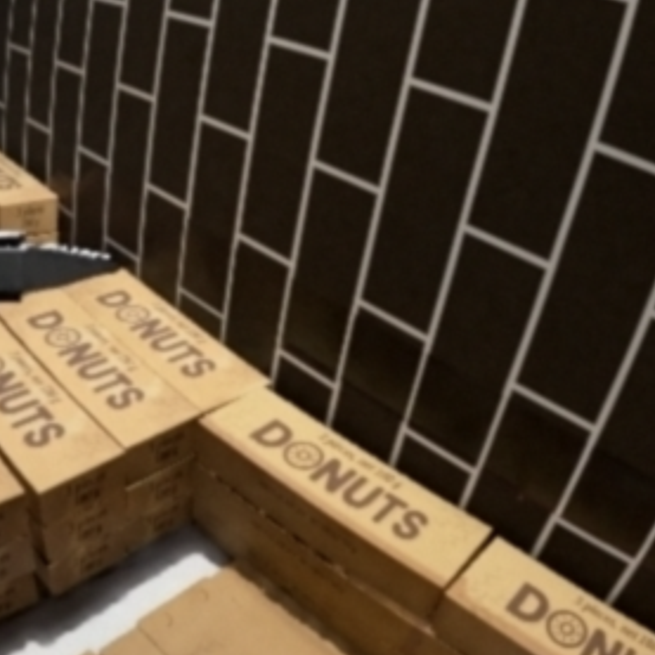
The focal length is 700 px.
Estimate depth: the spot at pixel (x=646, y=310).
46.3 centimetres
Could you estimate how far the spot at pixel (x=594, y=180) is from the camera?
46.0 centimetres
If I'm looking through this camera, how far away is the spot at pixel (x=448, y=611)?
53.2 centimetres
how far away is the spot at pixel (x=303, y=282) from the camera in this shot
67.2 centimetres
Camera-wise, the spot at pixel (x=225, y=339) or the spot at pixel (x=559, y=445), which is closer?
the spot at pixel (x=559, y=445)
